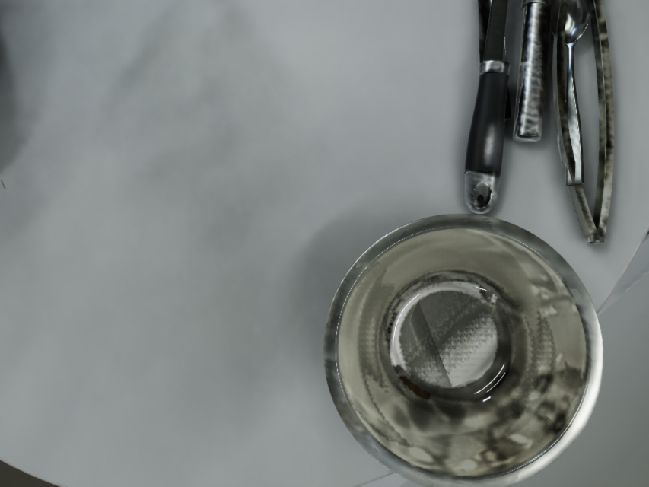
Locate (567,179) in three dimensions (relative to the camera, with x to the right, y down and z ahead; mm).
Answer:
(206, -54, 424)

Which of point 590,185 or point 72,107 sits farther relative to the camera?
point 72,107

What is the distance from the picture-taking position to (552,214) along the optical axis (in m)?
0.440

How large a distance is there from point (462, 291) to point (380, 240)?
4.34 inches

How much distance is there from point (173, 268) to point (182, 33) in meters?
0.230

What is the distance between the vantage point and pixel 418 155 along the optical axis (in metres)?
0.462

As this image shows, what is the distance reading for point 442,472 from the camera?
1.200ft

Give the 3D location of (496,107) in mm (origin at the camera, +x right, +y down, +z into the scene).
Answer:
(146, -115, 427)

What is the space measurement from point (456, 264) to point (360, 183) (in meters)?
0.114

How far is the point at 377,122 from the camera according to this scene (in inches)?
18.50

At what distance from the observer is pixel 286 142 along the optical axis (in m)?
0.481

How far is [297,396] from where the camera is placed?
459mm

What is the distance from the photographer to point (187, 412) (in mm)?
472

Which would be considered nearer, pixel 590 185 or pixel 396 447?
pixel 396 447

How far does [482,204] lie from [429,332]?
0.122m

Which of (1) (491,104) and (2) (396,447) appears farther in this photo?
(1) (491,104)

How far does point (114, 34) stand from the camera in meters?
0.516
